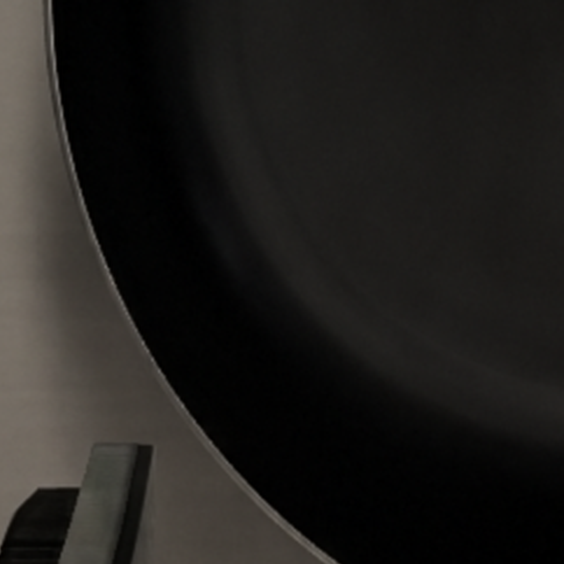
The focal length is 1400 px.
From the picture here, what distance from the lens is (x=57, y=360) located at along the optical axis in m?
0.349

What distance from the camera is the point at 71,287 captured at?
345mm

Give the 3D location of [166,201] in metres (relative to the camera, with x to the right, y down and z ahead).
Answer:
(-0.025, -0.018, 0.309)

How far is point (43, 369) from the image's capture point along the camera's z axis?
0.349 m

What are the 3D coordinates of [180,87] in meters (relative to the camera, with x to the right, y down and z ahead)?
(-0.023, -0.045, 0.323)

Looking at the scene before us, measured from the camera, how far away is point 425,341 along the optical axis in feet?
1.127

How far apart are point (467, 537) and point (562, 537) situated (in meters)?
0.029

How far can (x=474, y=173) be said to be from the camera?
33.5 cm

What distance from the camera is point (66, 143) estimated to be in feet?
0.760

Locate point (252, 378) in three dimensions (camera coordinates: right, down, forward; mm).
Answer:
(-6, 20, 299)

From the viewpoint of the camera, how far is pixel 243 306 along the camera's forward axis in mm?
321

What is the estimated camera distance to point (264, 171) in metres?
0.336

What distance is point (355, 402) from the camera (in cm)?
33.0
